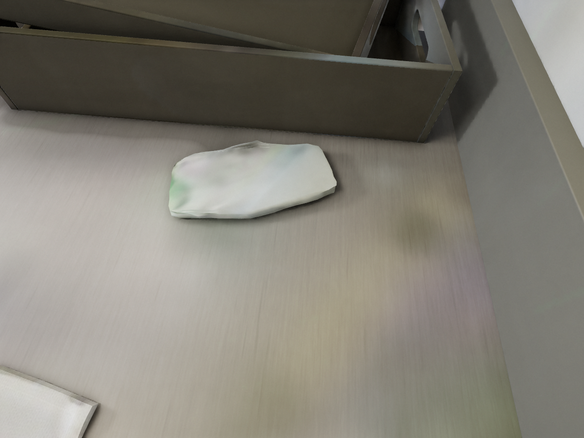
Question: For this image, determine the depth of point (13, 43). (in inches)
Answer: approx. 11.3in

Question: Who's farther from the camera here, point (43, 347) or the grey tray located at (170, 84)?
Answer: the grey tray located at (170, 84)

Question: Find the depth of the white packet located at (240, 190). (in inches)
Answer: approx. 11.8in

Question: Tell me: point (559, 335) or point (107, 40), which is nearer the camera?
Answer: point (559, 335)

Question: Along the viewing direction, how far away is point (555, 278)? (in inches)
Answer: approx. 8.2in

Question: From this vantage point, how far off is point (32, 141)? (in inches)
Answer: approx. 13.0in

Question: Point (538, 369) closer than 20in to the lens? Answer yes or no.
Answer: yes

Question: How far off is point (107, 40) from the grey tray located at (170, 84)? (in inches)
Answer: approx. 2.2in

